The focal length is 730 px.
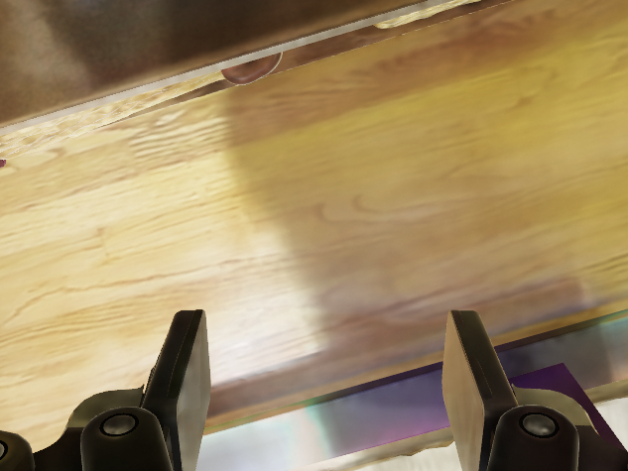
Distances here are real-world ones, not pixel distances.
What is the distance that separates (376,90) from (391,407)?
1.310 feet

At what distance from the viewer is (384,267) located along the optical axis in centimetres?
96.5

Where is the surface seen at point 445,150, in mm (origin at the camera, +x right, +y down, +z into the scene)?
(169, -109, 927)

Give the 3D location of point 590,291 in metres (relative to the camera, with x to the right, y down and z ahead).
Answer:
(0.363, 0.073, 0.950)

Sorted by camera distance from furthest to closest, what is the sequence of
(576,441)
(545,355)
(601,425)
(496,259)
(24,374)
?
(24,374), (496,259), (545,355), (601,425), (576,441)

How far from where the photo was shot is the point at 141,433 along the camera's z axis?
0.110 meters

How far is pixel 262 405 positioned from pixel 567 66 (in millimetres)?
604

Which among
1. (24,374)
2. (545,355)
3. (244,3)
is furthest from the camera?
(24,374)

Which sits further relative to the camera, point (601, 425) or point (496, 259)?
point (496, 259)

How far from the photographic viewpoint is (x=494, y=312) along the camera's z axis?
966 mm

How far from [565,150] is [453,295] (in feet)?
0.776

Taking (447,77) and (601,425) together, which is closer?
(601,425)

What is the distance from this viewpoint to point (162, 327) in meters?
1.007

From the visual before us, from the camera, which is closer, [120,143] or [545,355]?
[545,355]

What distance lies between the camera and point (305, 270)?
0.974 meters

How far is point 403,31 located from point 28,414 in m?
0.745

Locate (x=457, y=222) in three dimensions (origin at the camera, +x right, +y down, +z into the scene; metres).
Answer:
(0.188, -0.017, 0.945)

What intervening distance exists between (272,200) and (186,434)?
83.4cm

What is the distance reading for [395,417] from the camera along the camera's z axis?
913mm

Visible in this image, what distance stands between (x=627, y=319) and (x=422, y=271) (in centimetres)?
25.6

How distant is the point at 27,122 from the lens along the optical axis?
184 millimetres

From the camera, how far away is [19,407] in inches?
41.27

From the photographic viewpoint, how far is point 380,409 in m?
0.912
